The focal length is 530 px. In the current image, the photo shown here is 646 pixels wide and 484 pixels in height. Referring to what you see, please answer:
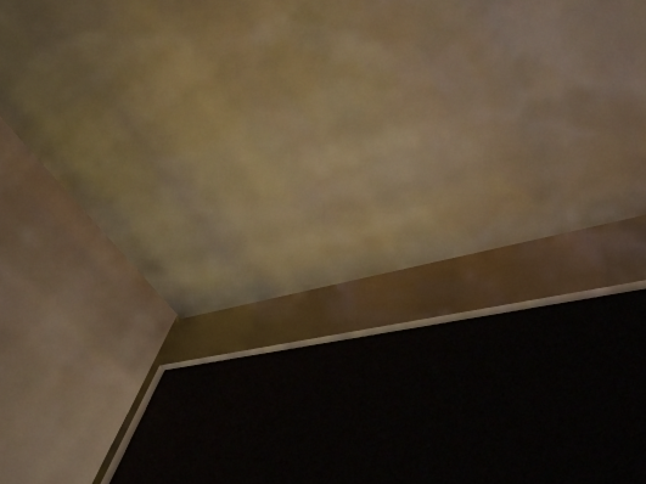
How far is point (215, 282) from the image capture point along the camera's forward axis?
659 mm

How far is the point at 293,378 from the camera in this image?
1.806 ft

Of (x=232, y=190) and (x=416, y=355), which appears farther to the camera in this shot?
(x=232, y=190)

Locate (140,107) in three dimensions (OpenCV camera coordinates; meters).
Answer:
(-0.178, -0.131, 0.512)

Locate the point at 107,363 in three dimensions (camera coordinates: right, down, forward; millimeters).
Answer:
(-247, 139, 596)

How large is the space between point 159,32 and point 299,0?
0.424ft

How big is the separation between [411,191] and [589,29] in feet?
0.639

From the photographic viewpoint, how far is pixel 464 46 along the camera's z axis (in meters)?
0.423

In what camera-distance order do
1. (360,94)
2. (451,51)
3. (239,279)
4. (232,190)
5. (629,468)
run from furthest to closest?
(239,279) > (232,190) > (360,94) > (451,51) > (629,468)

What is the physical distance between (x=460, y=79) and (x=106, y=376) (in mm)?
482

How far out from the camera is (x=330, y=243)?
1.911 ft

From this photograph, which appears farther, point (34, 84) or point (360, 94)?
point (34, 84)

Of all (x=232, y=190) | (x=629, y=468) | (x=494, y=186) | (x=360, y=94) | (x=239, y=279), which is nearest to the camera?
(x=629, y=468)

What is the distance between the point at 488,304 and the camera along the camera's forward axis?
0.495 m

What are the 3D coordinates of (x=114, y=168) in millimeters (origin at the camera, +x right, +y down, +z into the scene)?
(-226, -80, 568)

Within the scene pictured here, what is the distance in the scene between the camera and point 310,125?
19.37 inches

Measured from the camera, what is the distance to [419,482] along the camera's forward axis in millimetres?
406

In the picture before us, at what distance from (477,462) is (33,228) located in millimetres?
485

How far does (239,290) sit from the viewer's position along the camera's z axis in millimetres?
660

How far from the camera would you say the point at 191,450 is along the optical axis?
0.539 meters

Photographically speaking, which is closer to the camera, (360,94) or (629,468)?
(629,468)

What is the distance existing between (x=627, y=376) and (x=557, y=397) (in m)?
0.050

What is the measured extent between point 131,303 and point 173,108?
26.7 centimetres
